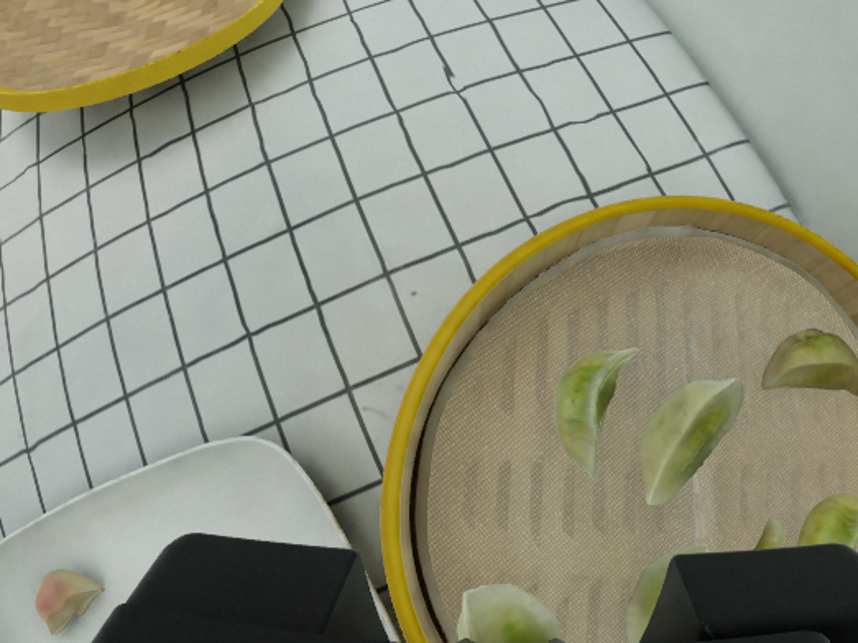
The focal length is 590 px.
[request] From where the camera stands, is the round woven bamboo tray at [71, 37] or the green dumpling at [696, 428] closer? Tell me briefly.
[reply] I'd say the green dumpling.
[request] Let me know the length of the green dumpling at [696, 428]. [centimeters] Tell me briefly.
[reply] 5.4 centimetres.
